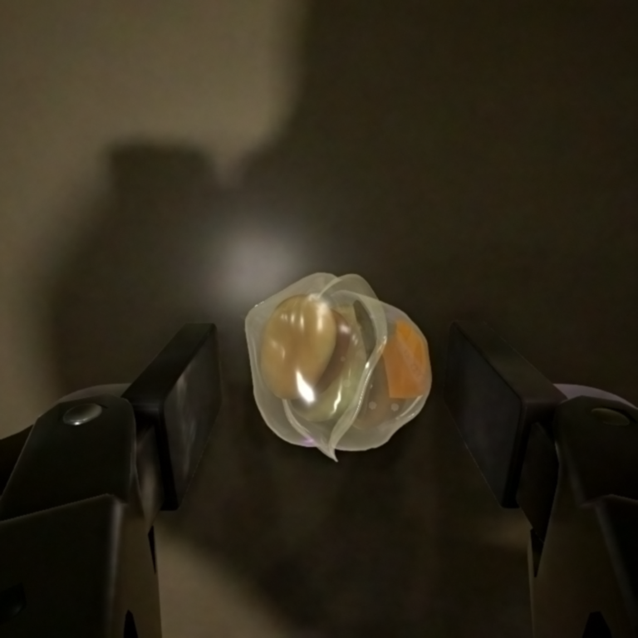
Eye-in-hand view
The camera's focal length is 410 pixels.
Which lies at the greater depth: point (516,610) or point (107,18)? -> Point (516,610).
Which lies at the greater depth: point (529,408) or point (111,66)? -> Point (111,66).
Guess how far point (418,168) is from the lens. (Unit: centimeters) -> Roughly 10 centimeters.
